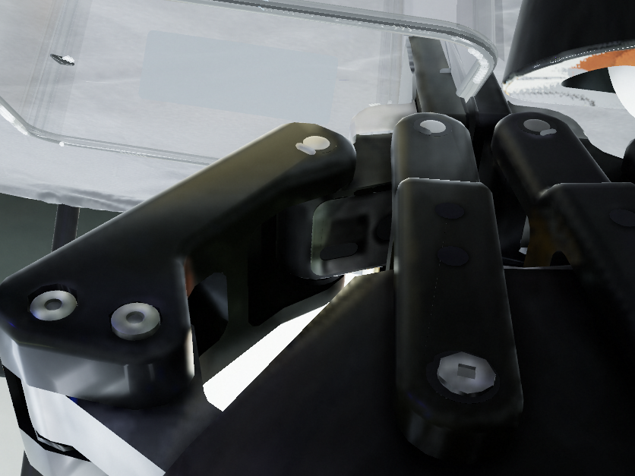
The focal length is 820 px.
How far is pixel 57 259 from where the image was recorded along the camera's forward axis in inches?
3.79

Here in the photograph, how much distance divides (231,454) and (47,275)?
0.107ft

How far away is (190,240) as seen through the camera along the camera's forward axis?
101 mm

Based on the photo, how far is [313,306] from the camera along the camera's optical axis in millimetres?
130

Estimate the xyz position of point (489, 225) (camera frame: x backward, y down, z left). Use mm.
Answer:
(-99, -1, -20)

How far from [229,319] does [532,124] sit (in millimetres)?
55

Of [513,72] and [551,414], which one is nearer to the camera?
[551,414]

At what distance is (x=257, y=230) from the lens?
0.126 metres

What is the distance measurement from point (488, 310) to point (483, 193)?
2.2 centimetres

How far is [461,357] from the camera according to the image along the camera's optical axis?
8.0cm

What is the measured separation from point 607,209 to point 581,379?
0.025 meters

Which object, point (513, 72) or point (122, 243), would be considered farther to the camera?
point (513, 72)

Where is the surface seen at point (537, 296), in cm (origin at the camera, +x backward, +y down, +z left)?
(-9.9, 0.7, -2.6)

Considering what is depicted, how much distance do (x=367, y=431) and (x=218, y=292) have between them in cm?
4.0

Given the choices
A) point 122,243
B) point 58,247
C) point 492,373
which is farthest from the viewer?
point 58,247

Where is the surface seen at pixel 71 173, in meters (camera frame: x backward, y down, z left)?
(-0.733, -0.059, 0.223)

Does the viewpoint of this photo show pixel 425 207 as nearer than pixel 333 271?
Yes

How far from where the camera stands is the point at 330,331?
0.303ft

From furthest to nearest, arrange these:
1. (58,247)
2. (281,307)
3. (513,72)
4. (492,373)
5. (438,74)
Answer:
(58,247), (513,72), (438,74), (281,307), (492,373)

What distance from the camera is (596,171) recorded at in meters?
0.117

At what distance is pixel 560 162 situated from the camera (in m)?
0.118

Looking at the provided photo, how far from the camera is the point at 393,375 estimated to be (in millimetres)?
86
